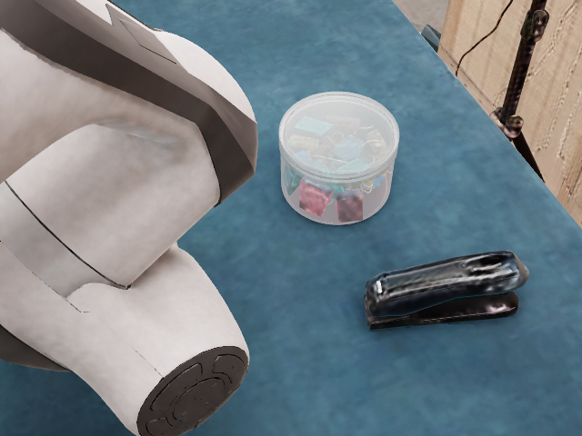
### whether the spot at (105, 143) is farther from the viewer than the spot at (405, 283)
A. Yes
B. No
B. No

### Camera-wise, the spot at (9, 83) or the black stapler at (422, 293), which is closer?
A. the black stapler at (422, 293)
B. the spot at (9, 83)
B. the spot at (9, 83)

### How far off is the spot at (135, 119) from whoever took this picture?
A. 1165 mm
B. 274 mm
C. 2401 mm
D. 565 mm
B. 274 mm

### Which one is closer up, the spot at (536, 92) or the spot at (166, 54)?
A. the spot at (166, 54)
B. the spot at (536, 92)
A. the spot at (166, 54)

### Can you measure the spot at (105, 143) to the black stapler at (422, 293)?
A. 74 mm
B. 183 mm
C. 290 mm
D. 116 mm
C. 290 mm

